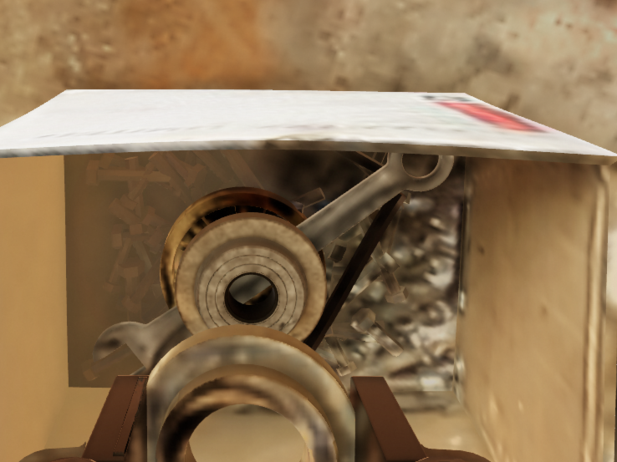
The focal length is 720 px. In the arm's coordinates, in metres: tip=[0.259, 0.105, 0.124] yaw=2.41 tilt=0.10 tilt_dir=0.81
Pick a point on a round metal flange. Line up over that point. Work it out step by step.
Round metal flange: at (278, 241)
Where the gripper would land: (243, 248)
Gap right in the picture ~ 0.013 m
Gap up in the picture ~ 0.001 m
Picture right, in the arm's axes = (cos(yaw), sin(yaw)) = (cos(2.41), sin(2.41)) = (-0.744, 0.668)
Picture up, in the arm's axes = (-sin(yaw), cos(yaw)) = (-0.668, -0.744)
Move = gap right * picture right + gap up * picture up = 0.013 * (-0.744, 0.668) + 0.001 * (-0.668, -0.744) = (-0.010, 0.008) m
New position = tip + move = (0.259, 0.105) + (-0.010, 0.008) = (0.249, 0.113) m
Distance to move = sqrt((-0.010)**2 + 0.008**2) = 0.013 m
Lined up before moving (within 0.02 m)? 0.013 < 0.02, so yes
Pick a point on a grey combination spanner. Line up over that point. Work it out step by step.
Grey combination spanner: at (390, 173)
Where the gripper would land: (243, 248)
Gap right in the picture ~ 0.056 m
Gap up in the picture ~ 0.025 m
Picture right, in the arm's axes = (cos(yaw), sin(yaw)) = (cos(2.41), sin(2.41)) = (-0.744, 0.668)
Picture up, in the arm's axes = (-sin(yaw), cos(yaw)) = (-0.668, -0.744)
Move = gap right * picture right + gap up * picture up = 0.056 * (-0.744, 0.668) + 0.025 * (-0.668, -0.744) = (-0.058, 0.019) m
New position = tip + move = (0.259, 0.105) + (-0.058, 0.019) = (0.201, 0.124) m
Distance to move = sqrt((-0.058)**2 + 0.019**2) = 0.061 m
Lined up before moving (within 0.02 m)? 0.061 >= 0.02, so no
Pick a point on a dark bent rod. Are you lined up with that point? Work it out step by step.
Dark bent rod: at (318, 331)
Where the gripper would land: (243, 248)
Gap right in the picture ~ 0.031 m
Gap up in the picture ~ -0.043 m
Picture right, in the arm's axes = (cos(yaw), sin(yaw)) = (cos(2.41), sin(2.41)) = (-0.744, 0.668)
Picture up, in the arm's axes = (-sin(yaw), cos(yaw)) = (-0.668, -0.744)
Move = gap right * picture right + gap up * picture up = 0.031 * (-0.744, 0.668) + (-0.043) * (-0.668, -0.744) = (0.006, 0.053) m
New position = tip + move = (0.259, 0.105) + (0.006, 0.053) = (0.265, 0.158) m
Distance to move = sqrt(0.006**2 + 0.053**2) = 0.053 m
Lined up (within 0.02 m)? 0.053 >= 0.02, so no
